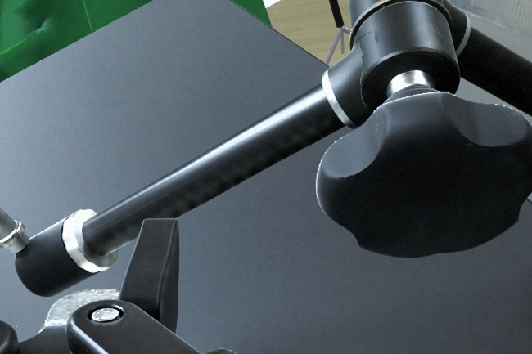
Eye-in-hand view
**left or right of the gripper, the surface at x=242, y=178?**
left

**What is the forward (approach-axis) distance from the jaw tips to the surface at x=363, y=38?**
133 mm

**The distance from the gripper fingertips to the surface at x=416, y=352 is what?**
304 mm

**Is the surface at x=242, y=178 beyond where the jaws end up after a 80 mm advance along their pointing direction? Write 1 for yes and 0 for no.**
1

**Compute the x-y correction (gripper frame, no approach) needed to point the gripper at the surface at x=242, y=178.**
left: 28 mm, down: 41 mm

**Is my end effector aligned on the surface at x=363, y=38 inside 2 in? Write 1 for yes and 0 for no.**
1

